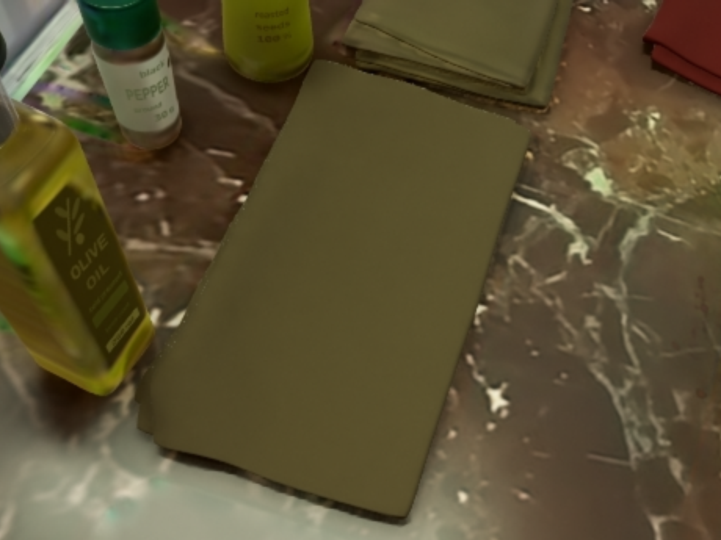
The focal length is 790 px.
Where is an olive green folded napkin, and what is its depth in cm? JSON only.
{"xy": [367, 270], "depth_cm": 40.8}
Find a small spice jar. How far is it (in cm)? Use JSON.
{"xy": [121, 72], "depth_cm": 39.0}
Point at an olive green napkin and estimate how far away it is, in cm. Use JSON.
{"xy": [541, 96], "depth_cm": 48.7}
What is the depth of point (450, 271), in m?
0.412
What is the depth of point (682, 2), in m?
0.541
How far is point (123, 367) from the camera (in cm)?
36.2
